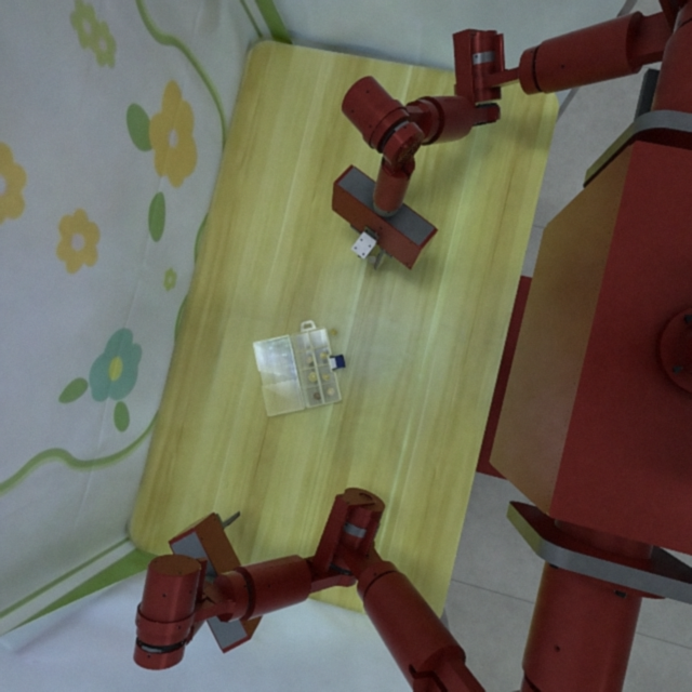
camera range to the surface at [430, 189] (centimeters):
89.0
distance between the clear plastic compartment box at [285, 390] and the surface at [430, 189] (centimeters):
46.0
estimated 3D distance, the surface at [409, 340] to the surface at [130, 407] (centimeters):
50.4
